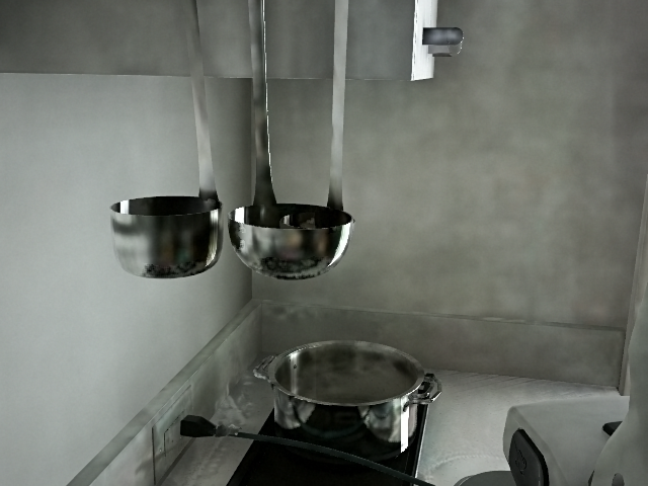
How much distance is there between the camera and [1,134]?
55.2 cm

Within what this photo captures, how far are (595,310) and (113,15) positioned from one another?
0.949 meters

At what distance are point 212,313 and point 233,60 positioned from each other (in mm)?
641

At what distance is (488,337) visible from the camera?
119.0 cm

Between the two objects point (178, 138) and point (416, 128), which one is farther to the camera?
point (416, 128)

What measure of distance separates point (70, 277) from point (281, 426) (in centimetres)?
36.7

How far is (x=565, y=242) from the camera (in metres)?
1.147

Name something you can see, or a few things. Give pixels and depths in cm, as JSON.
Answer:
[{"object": "steel stockpot", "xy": [350, 398], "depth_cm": 104.4}, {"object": "hanging ladle", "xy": [180, 225], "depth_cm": 40.8}]

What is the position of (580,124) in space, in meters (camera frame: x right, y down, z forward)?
(0.412, -0.191, 1.100)

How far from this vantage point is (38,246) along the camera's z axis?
612 mm

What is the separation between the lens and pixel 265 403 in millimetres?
1080

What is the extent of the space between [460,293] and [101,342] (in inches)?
26.33

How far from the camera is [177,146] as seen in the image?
35.35 inches

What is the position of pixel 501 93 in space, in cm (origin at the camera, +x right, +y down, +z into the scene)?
(28.9, -24.3, 111.3)

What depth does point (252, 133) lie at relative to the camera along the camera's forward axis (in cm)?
121.0

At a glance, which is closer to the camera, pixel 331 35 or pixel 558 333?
pixel 331 35

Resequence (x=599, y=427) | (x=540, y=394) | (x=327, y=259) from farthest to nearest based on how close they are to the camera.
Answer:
(x=540, y=394)
(x=327, y=259)
(x=599, y=427)

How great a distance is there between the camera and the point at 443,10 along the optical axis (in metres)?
1.101
